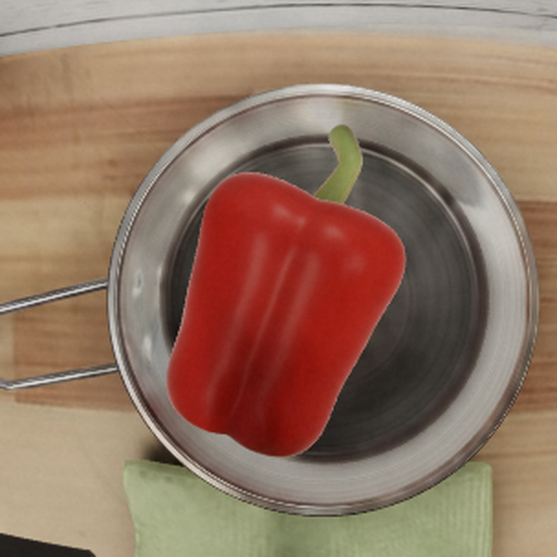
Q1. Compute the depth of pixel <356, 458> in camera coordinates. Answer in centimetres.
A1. 14.4 centimetres.

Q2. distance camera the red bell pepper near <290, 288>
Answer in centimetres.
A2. 10.4 centimetres.

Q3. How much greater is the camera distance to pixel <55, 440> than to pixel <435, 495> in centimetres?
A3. 2.2 centimetres.

